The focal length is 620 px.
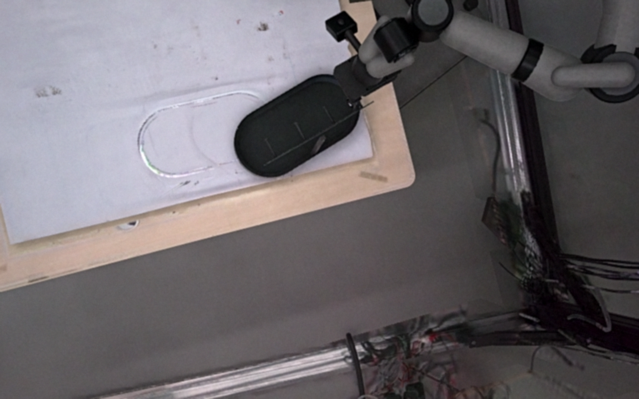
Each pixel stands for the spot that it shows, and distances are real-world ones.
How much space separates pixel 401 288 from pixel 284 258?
0.401 meters

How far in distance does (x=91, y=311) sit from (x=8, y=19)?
0.941m

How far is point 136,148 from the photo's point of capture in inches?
51.80

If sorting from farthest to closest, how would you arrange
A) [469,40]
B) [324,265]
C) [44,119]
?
1. [324,265]
2. [44,119]
3. [469,40]

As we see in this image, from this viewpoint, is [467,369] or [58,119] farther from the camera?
[467,369]

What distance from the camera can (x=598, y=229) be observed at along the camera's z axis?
217.4 cm

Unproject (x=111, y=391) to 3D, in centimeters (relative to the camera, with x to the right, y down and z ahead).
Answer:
(-63.5, 58.6, 189.5)

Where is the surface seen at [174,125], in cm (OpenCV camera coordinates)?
(-31.2, -16.0, 133.0)

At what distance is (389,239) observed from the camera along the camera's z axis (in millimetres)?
2052

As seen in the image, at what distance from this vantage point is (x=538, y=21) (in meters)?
2.165

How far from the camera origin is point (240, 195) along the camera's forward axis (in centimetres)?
136.8

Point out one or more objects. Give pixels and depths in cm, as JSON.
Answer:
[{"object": "black peg stand", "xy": [304, 131], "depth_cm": 137.1}]

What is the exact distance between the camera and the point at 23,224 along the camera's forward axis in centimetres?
127.4

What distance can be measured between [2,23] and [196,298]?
98.3cm

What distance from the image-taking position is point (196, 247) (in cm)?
195.1

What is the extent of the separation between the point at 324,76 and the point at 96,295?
1035 millimetres

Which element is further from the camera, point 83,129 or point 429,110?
point 429,110

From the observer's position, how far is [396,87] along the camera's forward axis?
73.19 inches
